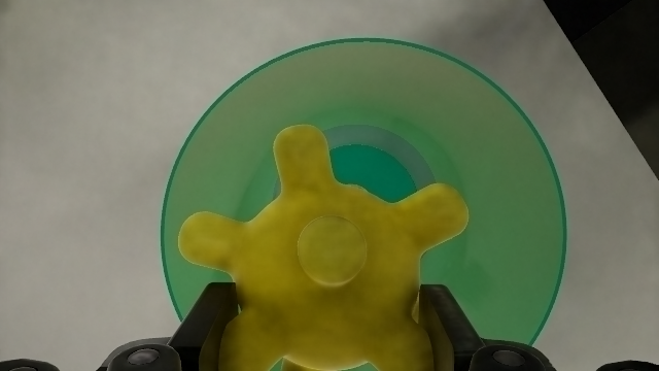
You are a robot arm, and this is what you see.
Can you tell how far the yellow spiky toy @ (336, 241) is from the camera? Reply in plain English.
The z-distance from the camera to the yellow spiky toy @ (336, 241) is 10.0 centimetres.
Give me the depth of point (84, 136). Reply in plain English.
The image puts point (84, 136) at a depth of 27.6 centimetres.
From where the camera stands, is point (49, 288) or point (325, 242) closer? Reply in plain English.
Between point (49, 288) and point (325, 242), the lens is nearest to point (325, 242).
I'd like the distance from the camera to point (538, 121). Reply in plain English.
The image puts point (538, 121) at a depth of 26.9 centimetres.
